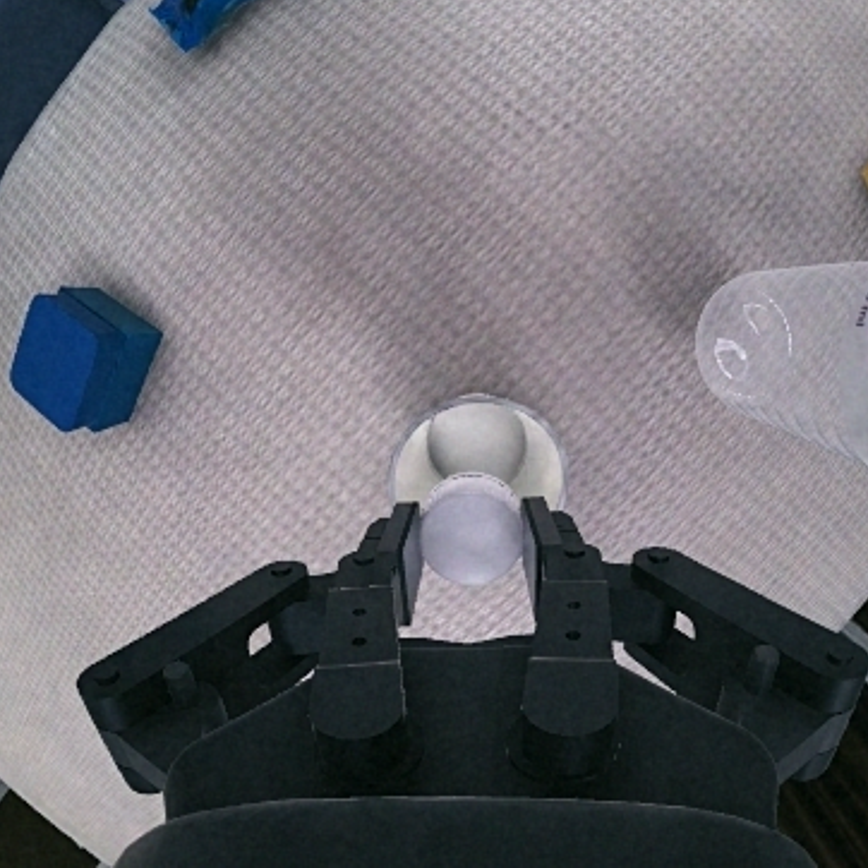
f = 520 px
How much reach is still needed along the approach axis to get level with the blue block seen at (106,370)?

8.5 centimetres

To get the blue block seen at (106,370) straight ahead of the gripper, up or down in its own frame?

up

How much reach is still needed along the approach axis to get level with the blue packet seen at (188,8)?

10.3 centimetres

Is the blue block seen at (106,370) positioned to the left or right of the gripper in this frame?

left

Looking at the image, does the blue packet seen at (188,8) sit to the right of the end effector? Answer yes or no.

no

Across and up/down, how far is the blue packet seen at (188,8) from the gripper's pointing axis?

left by 16.3 centimetres and up by 25.4 centimetres

